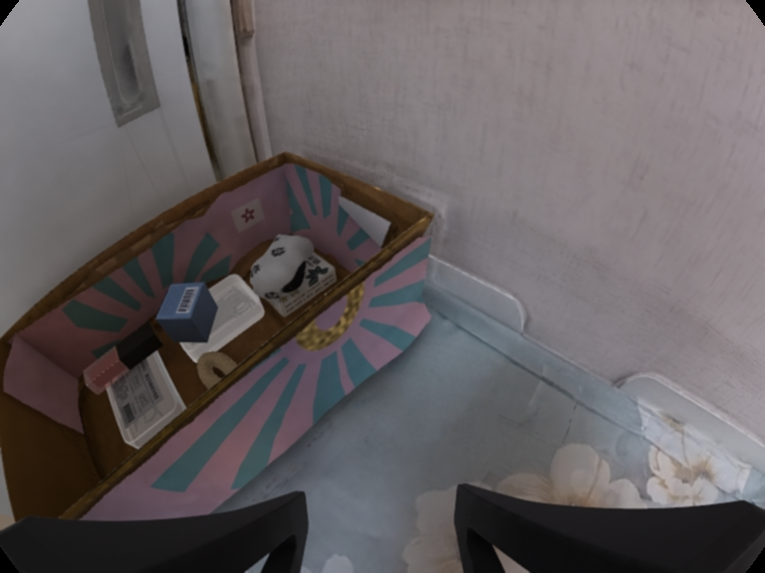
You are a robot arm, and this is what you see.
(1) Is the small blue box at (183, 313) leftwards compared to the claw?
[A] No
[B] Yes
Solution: B
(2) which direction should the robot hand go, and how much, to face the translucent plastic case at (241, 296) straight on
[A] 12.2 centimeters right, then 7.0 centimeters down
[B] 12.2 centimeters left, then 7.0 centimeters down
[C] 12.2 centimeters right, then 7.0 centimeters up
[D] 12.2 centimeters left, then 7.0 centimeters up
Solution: D
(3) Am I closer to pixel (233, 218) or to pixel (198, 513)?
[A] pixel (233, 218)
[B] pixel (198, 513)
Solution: B
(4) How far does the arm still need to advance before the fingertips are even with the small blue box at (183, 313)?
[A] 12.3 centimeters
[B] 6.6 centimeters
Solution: A
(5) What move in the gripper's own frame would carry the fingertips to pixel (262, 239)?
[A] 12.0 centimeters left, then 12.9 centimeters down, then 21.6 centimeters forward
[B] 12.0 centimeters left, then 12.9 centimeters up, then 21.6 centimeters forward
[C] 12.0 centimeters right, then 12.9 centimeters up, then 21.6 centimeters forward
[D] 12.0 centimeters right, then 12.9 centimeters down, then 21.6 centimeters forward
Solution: B
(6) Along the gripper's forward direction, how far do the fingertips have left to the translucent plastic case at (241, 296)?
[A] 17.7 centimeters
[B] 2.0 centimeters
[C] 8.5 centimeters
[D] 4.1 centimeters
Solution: A
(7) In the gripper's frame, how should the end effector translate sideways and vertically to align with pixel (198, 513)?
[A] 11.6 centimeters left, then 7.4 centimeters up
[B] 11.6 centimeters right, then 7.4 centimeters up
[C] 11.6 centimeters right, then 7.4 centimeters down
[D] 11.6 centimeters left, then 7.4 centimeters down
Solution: D
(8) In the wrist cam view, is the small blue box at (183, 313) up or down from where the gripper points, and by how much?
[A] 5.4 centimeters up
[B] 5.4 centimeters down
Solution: A
